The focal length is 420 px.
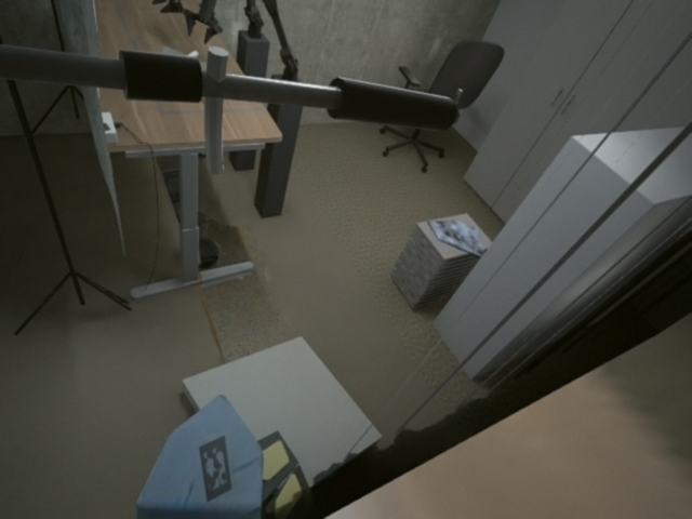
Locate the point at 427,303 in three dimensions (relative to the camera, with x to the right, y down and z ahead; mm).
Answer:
(511, 274, 2642)

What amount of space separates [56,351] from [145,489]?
92.1 centimetres

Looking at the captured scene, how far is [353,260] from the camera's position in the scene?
109.18 inches

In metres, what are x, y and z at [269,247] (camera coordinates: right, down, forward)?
(-0.480, -0.078, 2.658)

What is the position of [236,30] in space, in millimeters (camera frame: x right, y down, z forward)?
(-743, -1549, 2858)

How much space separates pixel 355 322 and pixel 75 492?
4.806ft

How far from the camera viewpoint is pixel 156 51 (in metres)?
2.064

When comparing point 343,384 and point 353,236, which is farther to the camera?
point 353,236

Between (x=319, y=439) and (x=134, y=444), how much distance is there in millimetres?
766

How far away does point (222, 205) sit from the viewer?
2786 millimetres

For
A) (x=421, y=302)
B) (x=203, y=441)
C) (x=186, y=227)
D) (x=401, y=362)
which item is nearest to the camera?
(x=203, y=441)

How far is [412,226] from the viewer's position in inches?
124.59

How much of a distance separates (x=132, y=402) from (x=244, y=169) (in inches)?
70.32

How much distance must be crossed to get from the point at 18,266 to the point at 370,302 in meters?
1.868

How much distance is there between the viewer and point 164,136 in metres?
1.654

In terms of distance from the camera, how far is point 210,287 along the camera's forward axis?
2.348 m

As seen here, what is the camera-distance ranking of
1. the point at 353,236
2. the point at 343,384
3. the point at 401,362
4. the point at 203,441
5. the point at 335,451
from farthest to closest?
the point at 353,236
the point at 401,362
the point at 343,384
the point at 335,451
the point at 203,441

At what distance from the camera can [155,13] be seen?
2327 millimetres

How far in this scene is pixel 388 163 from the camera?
3.645 meters

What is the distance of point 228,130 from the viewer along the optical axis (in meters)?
1.792

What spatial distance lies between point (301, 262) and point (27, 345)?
4.656ft

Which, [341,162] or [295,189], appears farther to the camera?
[341,162]

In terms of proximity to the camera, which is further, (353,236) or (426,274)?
(353,236)
